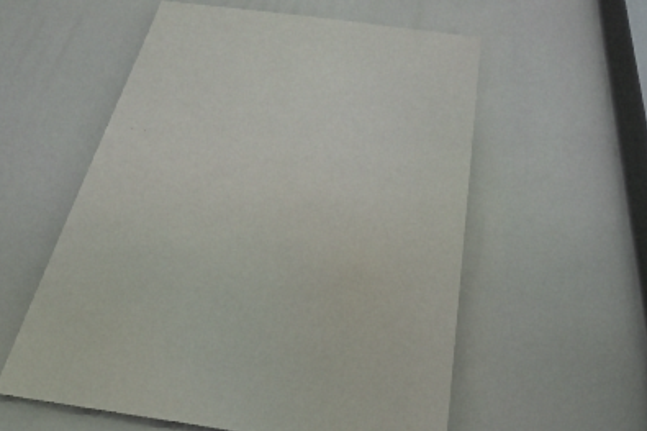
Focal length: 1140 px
the postcard near (226, 148) est. width = 93 mm
